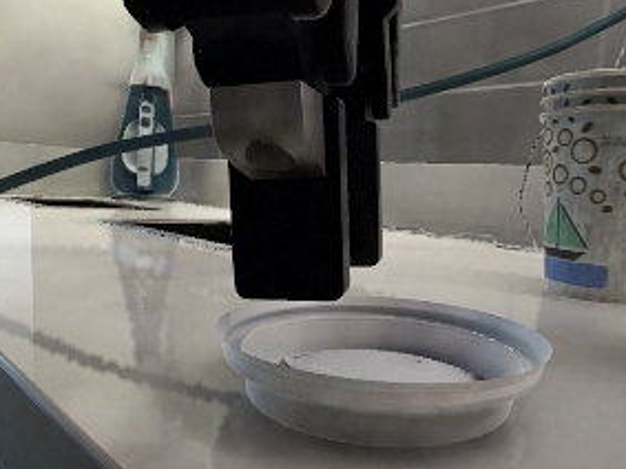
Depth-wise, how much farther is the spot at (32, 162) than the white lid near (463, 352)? 98.2 centimetres
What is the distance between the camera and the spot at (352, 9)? 9.5 centimetres
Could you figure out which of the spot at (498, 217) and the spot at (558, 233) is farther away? the spot at (498, 217)
